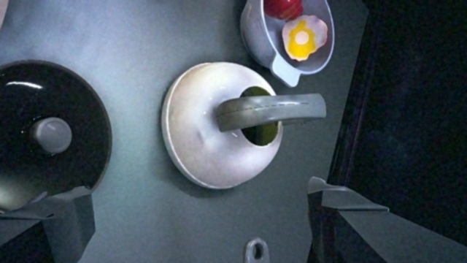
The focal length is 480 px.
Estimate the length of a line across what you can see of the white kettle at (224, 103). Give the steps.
Physical span ≈ 11.5 cm
Edges: (193, 66), (272, 159)
Span in the image = √((272 − 193)² + (159 − 66)²) = 122 px
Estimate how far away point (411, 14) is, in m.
0.688
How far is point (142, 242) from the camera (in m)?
0.422
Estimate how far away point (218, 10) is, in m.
0.519
